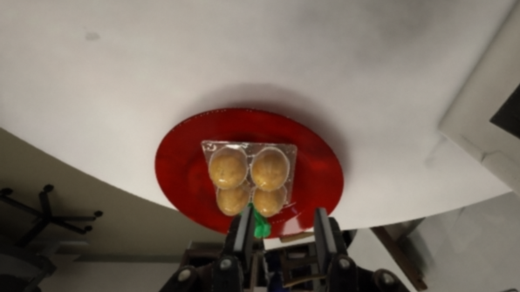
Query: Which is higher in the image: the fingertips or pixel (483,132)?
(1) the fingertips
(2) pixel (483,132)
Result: 2
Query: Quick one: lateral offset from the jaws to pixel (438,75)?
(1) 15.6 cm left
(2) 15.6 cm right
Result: 2
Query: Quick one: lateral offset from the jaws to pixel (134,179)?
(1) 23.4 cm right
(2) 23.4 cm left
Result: 2
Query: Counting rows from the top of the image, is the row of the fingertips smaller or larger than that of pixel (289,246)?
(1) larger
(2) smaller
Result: 2
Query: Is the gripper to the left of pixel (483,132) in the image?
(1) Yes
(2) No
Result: 1
